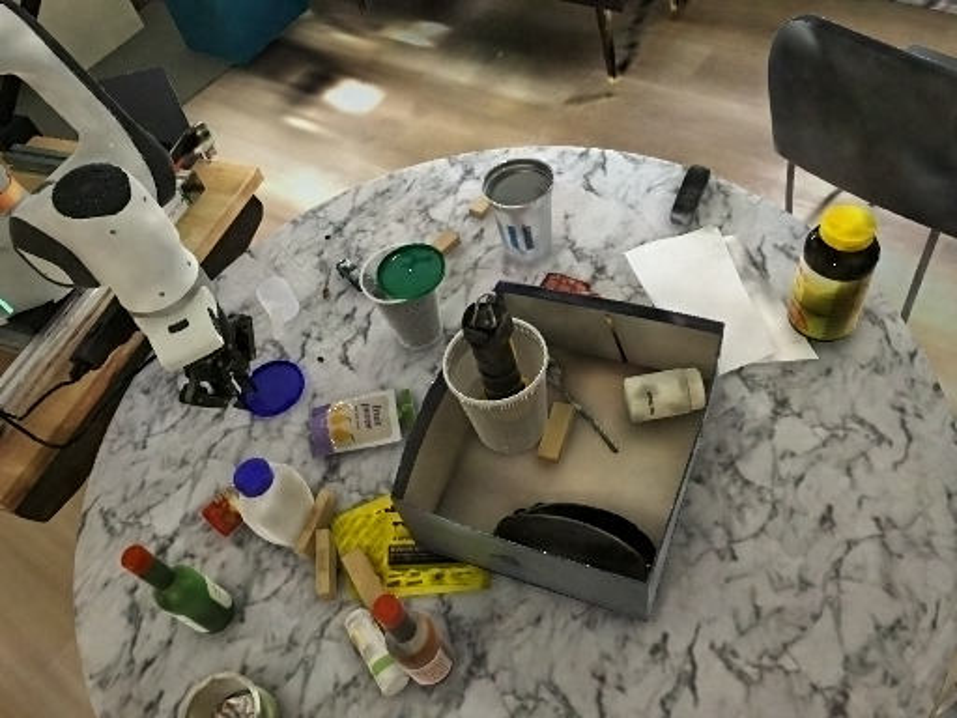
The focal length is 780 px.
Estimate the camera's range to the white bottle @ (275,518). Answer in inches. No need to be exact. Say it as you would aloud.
Thirty-three inches.
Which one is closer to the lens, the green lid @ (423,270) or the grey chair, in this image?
The green lid.
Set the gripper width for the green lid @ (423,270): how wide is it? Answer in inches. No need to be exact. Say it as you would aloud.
Three inches.
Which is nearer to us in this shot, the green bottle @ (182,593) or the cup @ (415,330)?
The green bottle.
